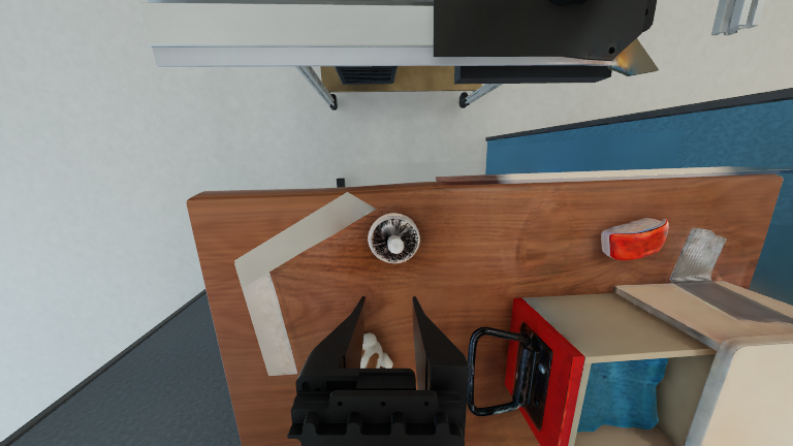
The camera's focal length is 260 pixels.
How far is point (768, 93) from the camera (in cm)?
35.3
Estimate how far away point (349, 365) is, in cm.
15.4
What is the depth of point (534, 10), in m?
0.188
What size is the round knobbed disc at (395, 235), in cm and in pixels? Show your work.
Real span ≈ 4.7 cm
Opposite edges: (375, 256), (411, 220)
Span in the image = √((411 − 375)² + (256 − 220)²) = 51 px
